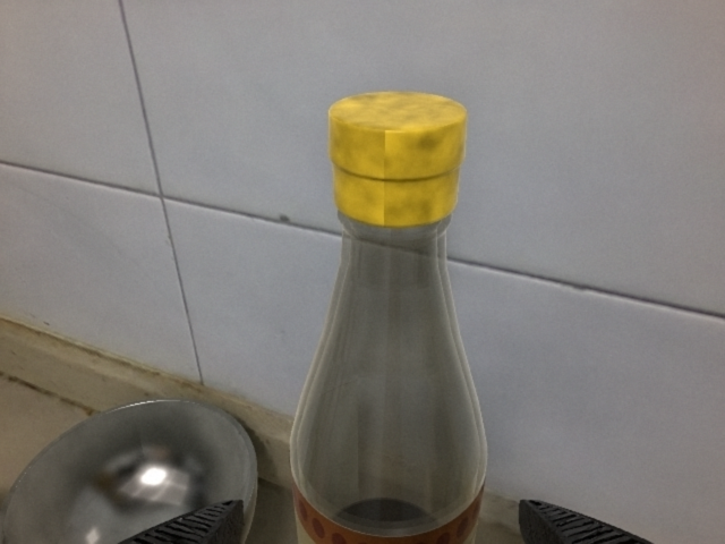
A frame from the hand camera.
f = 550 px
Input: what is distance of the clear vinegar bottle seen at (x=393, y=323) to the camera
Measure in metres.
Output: 0.132 m or so.
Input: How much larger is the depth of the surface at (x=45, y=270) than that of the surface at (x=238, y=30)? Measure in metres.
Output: 0.135 m, approximately.
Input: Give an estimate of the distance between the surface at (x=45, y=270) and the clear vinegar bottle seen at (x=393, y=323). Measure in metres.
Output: About 0.288 m.
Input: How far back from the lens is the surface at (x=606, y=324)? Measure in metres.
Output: About 0.199 m from the camera.
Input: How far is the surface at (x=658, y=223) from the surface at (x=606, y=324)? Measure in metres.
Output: My estimate is 0.042 m.
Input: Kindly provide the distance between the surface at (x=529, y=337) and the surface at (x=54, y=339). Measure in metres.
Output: Best guess: 0.308 m.
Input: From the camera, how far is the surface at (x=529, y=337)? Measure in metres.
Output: 0.215 m.
